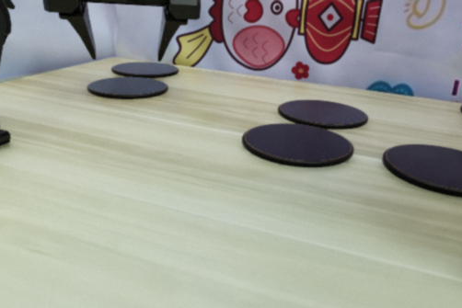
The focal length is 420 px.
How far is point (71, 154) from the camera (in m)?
0.38
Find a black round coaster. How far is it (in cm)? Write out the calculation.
Pixel: (99, 88)
Opposite edges: (87, 88), (168, 88)
Apparent size = 168 - 87 = 81 px
Real size ≈ 10.9 cm
Distance = focal length · real size / apparent size = 420 · 10.9 / 81 = 56.5 cm
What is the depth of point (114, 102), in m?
0.54
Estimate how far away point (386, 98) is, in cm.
63.3
